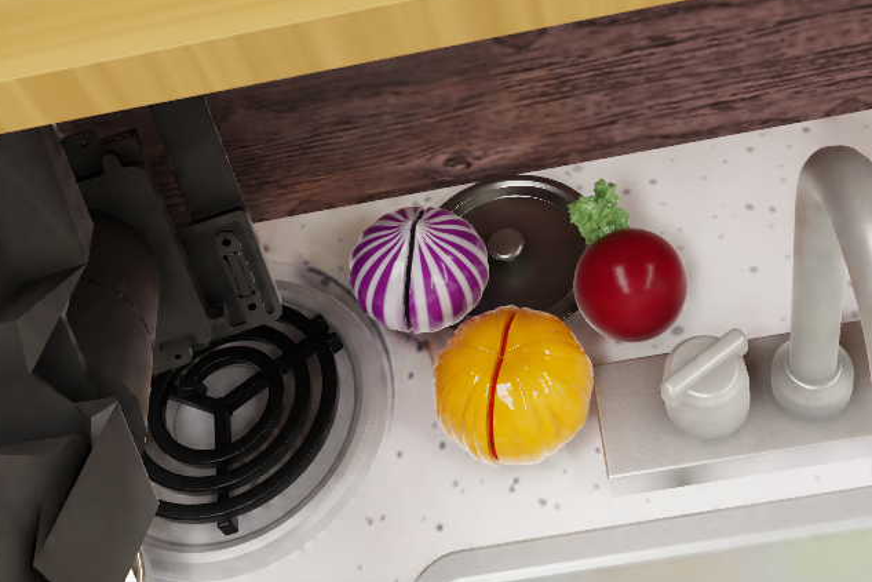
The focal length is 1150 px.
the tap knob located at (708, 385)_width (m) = 0.034
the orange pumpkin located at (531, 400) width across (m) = 0.062
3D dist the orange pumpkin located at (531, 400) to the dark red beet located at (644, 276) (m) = 0.070
